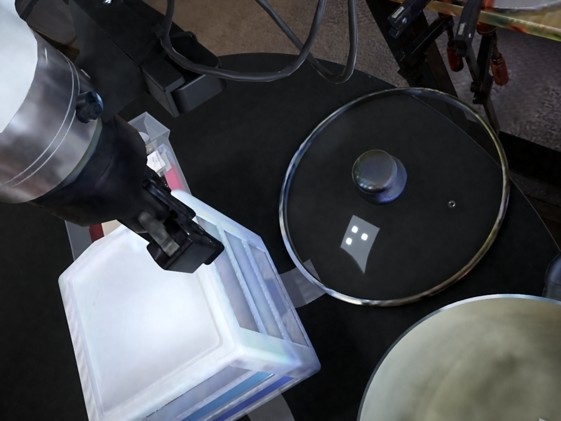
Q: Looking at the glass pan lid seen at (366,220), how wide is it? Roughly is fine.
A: I'd estimate 27 cm.
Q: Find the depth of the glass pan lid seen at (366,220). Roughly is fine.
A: Estimated at 64 cm.
